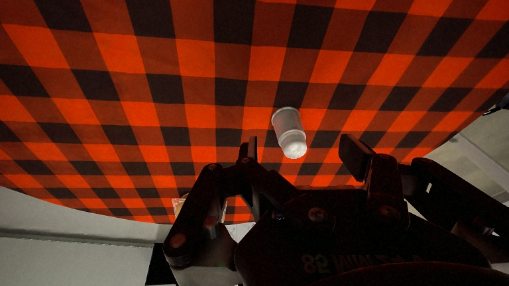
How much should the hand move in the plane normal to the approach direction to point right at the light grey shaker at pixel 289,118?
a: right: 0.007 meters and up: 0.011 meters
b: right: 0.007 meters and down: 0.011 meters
b
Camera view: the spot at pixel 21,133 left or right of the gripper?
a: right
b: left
b
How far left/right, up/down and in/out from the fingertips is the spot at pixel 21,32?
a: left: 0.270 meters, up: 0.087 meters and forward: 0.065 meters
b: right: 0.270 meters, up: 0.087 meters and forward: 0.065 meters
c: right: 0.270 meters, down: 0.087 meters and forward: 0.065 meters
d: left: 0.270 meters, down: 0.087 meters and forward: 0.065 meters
a
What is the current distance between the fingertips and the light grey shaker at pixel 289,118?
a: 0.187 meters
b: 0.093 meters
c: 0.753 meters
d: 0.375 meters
b
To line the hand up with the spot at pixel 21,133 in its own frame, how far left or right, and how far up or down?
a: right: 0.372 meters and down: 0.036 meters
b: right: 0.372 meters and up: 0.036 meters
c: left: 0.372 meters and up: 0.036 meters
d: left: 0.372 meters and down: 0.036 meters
d
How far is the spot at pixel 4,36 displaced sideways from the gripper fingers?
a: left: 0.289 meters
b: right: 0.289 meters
a
